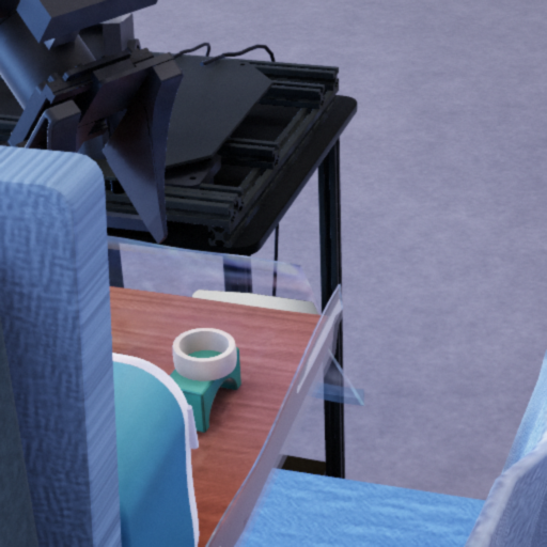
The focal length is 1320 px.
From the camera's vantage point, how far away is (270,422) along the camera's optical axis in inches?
34.20

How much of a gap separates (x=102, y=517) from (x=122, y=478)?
54 millimetres

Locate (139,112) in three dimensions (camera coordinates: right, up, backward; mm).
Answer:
(-87, 105, -862)

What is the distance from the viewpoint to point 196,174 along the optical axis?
1176 millimetres

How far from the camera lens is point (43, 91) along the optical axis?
2.649 feet

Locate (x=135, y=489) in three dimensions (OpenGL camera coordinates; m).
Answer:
(-0.064, -0.101, -0.617)

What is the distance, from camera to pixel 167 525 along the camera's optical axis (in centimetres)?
66.6

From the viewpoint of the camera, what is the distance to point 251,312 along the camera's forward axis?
0.990 metres

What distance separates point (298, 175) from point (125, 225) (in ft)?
0.638

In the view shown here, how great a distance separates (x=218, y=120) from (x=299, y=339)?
1.155ft

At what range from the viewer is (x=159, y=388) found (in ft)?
2.165

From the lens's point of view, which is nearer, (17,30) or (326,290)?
(17,30)

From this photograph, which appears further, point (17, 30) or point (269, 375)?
point (269, 375)

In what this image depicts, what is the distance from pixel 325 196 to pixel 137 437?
0.858 m

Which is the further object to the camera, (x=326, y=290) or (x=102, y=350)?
(x=326, y=290)

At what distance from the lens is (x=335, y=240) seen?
1482mm

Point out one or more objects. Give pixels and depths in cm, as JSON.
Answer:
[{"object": "ring", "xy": [201, 341], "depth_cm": 88.5}]

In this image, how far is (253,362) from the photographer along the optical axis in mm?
931
